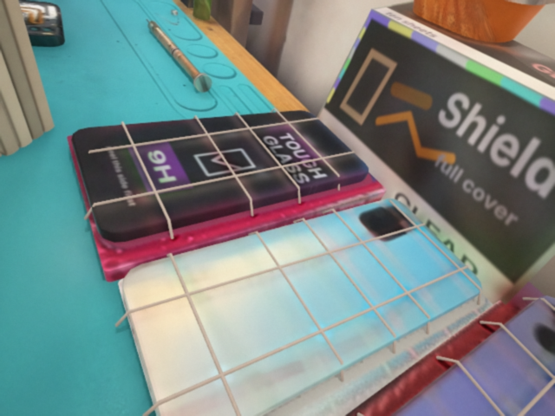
I'd like to know the distance between the light blue phone at pixel (336, 288) and the thin grey-beige packet at pixel (9, 57). Use cm.
They're about 19.3 centimeters apart.

Estimate depth: the small green bottle at pixel (199, 8). Use cm.
I'd estimate 37.8 centimeters.

Range to the black rectangular slab at pixel (122, 185) (cm)?
It's 16.4 centimeters away.

So how far is pixel (381, 14) from the small green bottle at pixel (199, 8) (cm)?
They're about 24.5 centimeters apart.

The thin grey-beige packet at pixel (9, 57) — depth (cm)?
That's 16.2 centimeters.

Is it the light blue phone at pixel (336, 288) or the copper screwdriver at pixel (205, 81) that's farther from the camera?
The copper screwdriver, by depth.

Estimate depth: pixel (482, 42). Use cm.
It's 19.7 centimeters away.

Now determine: pixel (22, 230) or pixel (240, 156), which is farther from the camera?
The more distant is pixel (240, 156).

